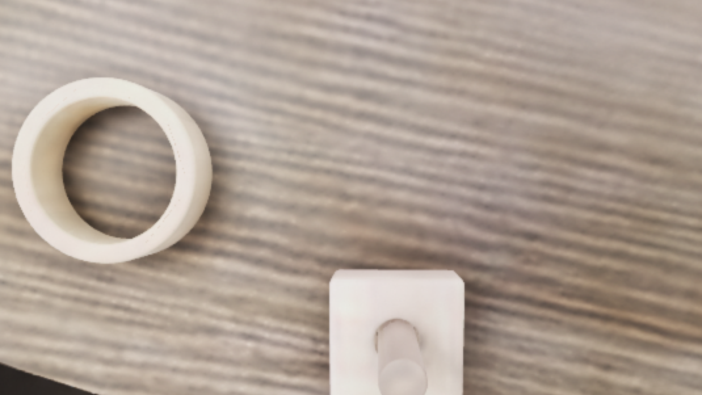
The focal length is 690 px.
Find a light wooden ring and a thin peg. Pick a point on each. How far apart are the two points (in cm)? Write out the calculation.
Light wooden ring: at (34, 147), depth ≈ 15.1 cm
Thin peg: at (396, 341), depth ≈ 13.3 cm
Offset across the image ≈ 8.8 cm
Depth offset = 15.1 − 13.3 = 1.8 cm
Distance = √(offset across the image² + depth offset²) = √(8.8² + 1.8²) = 9.0 cm
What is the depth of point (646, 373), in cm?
17.1
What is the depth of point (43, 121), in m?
0.150
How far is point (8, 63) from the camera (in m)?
0.164
